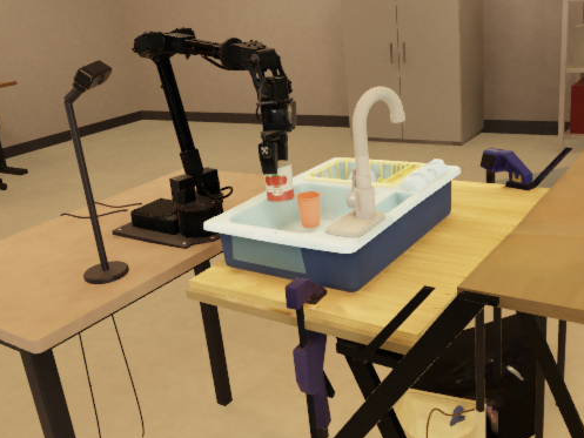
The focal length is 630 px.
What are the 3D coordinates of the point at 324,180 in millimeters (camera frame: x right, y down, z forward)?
(57, -68, 1101)

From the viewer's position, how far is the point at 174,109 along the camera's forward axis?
1168 mm

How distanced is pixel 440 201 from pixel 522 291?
403 mm

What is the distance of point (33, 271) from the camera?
1.140 m

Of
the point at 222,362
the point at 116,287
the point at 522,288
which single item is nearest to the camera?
the point at 522,288

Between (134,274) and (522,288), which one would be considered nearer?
(522,288)

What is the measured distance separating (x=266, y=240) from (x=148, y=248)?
0.376m

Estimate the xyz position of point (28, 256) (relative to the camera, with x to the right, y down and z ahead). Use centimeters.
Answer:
(-50.6, 7.2, 121.7)

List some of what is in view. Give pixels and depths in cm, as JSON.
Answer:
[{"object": "blue basin", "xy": [431, 211], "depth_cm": 103.4}, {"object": "cylindrical container", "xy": [274, 182], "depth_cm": 99.9}, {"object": "orange-red cup", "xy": [311, 208], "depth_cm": 104.5}]

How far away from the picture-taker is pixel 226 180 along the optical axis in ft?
5.171

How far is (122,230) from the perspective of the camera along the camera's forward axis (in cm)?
126.7

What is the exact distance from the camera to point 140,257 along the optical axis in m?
1.149

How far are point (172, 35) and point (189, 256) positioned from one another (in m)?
0.388

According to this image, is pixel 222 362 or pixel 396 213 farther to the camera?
pixel 222 362

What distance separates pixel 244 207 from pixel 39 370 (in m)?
0.405

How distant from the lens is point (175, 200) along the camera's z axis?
1193mm

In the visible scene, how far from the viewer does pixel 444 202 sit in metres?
1.074

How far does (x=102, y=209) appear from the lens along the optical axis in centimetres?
145.4
